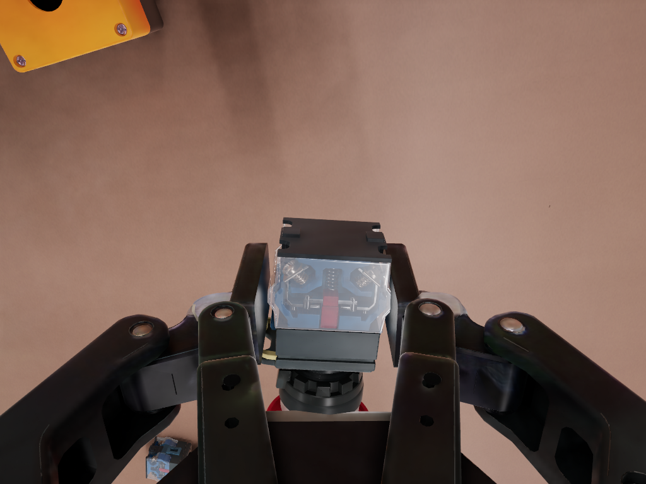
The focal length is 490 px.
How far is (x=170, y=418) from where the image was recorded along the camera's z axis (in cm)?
12.1

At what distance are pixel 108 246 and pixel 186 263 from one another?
0.07 meters

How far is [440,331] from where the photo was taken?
4.40 inches

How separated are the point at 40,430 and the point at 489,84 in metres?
0.35

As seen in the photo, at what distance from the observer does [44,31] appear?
28.2 cm

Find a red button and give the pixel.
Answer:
(346, 282)

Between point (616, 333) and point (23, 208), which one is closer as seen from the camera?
point (23, 208)

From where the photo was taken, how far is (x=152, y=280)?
439 millimetres

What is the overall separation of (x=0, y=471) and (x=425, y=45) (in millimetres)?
343

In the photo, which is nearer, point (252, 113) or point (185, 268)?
point (252, 113)

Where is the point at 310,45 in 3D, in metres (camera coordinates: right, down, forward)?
(-0.009, -0.139, 0.346)

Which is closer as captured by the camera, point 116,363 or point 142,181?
point 116,363

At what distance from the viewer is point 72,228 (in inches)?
16.33

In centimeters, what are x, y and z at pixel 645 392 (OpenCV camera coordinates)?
(33.1, 15.5, 50.2)

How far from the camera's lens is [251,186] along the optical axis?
0.40m

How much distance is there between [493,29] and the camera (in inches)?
13.43

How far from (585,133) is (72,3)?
36.0cm

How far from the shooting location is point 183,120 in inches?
14.62
